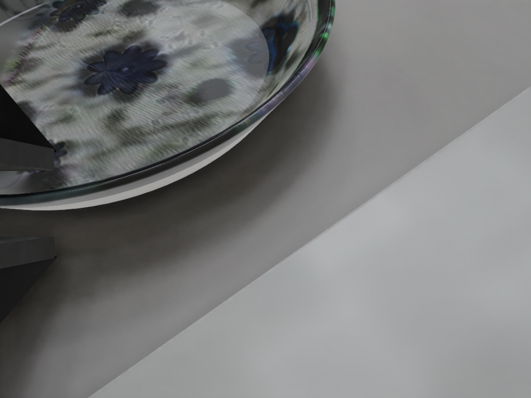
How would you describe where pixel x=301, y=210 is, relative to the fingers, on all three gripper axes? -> 8.2 cm to the right, 0.2 cm down and 2.8 cm forward in the hand's frame.
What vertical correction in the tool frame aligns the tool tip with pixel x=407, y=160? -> 1.5 cm up relative to the gripper axis.
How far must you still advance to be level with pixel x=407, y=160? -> 4.2 cm.
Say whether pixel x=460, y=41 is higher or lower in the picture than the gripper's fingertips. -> Pixel x=460, y=41 is higher in the picture.
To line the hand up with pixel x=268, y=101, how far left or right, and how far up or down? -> Move 7.3 cm to the right and 3.0 cm up.
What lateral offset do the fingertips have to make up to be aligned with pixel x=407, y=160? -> It's 11.7 cm to the right.
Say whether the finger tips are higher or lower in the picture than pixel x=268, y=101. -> In the picture, the finger tips appear lower than pixel x=268, y=101.
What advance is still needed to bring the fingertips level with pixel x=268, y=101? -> Pixel x=268, y=101: 1.3 cm.
